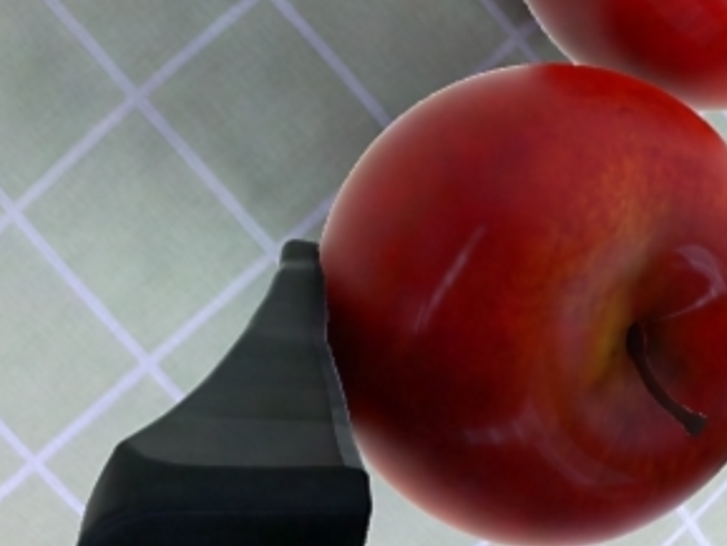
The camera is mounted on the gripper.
Input: Could you estimate how far the red apple @ 491,265 is from the camera in inches?
Output: 3.3 inches
Input: What distance is the point at 620,434 from the camera at in inches?
Output: 3.5 inches
Input: For this image, determine the depth of the point at 79,122. Measure in inches.
Output: 5.9 inches
Input: What's the camera depth reading for the point at 381,270 in inches?
Output: 3.6 inches
Input: Depth to the point at 705,225, please. Measure in inches.
Output: 3.4 inches
Input: Tell me if the point at 519,232 is nearer to the camera than 1 inch. (Y/N)
Output: N
Input: Estimate how far from the lens the point at 8,345 is. Measure in inches.
Output: 6.0 inches
